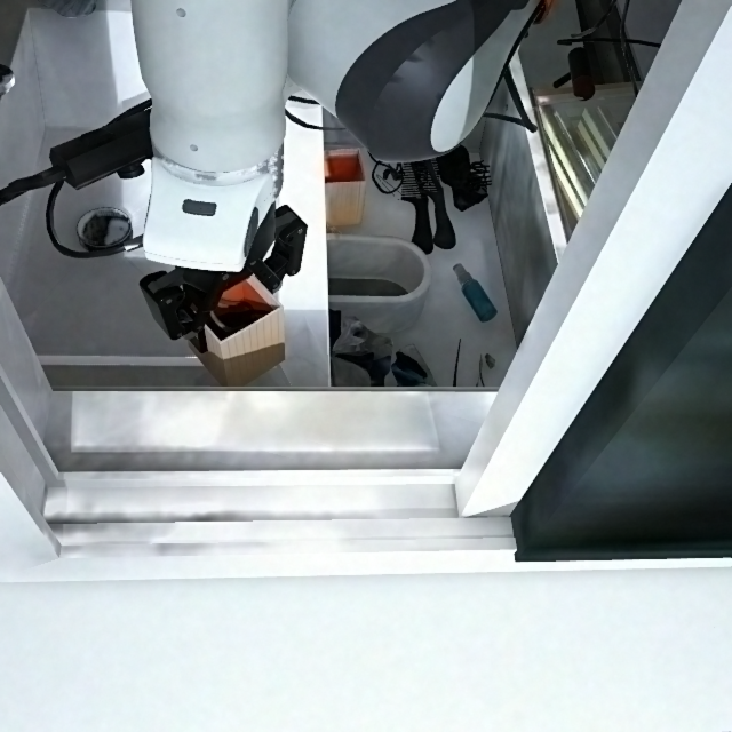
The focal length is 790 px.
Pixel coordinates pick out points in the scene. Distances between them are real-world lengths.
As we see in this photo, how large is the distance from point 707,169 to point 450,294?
2.917ft

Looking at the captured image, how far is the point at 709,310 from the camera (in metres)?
0.30

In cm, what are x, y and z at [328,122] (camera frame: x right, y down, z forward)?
(-6.0, -39.5, 128.3)

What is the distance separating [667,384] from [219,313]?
467mm

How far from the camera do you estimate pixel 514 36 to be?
1.560ft

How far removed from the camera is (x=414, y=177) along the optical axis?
50.35 inches

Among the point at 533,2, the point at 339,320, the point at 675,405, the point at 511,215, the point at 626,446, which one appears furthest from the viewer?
the point at 511,215

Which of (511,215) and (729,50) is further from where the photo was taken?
(511,215)

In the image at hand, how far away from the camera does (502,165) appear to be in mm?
1206

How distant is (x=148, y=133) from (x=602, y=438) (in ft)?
1.26

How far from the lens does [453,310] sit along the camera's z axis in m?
1.15

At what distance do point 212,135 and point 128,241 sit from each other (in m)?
0.11

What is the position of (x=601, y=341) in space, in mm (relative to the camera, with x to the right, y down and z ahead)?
(109, -11, 367)

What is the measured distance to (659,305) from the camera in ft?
1.10

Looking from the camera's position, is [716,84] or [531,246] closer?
[716,84]

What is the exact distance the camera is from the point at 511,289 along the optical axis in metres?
1.15

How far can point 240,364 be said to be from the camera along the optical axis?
683 mm
